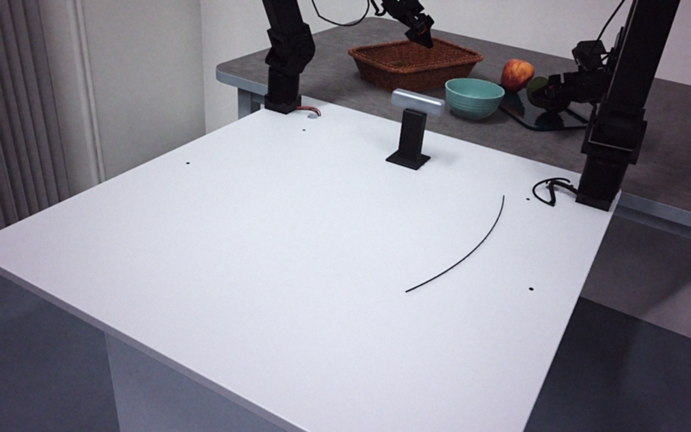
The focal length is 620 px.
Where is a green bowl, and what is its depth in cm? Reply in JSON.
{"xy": [479, 100], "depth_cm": 121.8}
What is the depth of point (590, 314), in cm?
196.1
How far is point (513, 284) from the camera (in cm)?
77.4
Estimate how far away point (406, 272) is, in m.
0.779
